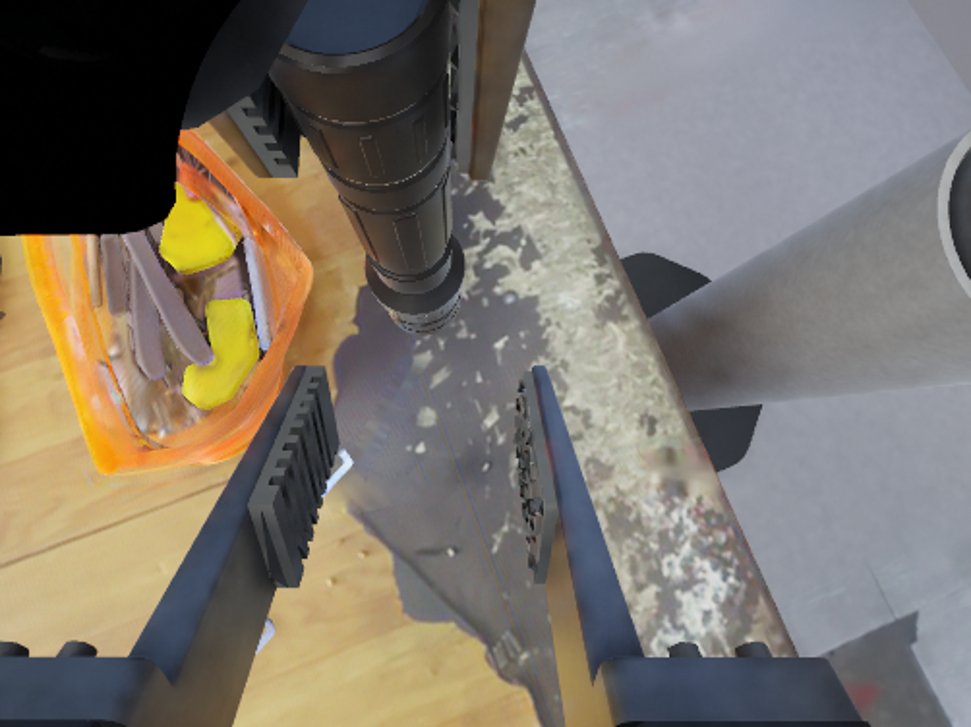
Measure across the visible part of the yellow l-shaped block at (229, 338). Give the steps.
Physical size ≈ 5.9 cm
Edges: (208, 409), (241, 299)
Size in the image = √((241 − 208)² + (409 − 299)²) = 115 px
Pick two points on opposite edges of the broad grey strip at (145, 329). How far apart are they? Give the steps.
Physical size ≈ 6.6 cm
Edges: (134, 263), (154, 380)
Size in the image = √((154 − 134)² + (380 − 263)²) = 119 px
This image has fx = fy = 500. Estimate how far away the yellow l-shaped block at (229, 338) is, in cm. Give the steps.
Depth = focal length × physical size / size in the image = 500 × 5.9 / 115 = 25.7 cm
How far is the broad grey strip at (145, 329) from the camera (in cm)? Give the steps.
Depth = focal length × physical size / size in the image = 500 × 6.6 / 119 = 27.7 cm
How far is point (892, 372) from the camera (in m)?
0.41
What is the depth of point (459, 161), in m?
0.08
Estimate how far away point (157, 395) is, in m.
0.26
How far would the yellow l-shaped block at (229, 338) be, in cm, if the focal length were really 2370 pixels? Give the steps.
Depth = focal length × physical size / size in the image = 2370 × 5.9 / 115 = 121.6 cm
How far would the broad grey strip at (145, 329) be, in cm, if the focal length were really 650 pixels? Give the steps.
Depth = focal length × physical size / size in the image = 650 × 6.6 / 119 = 36.1 cm
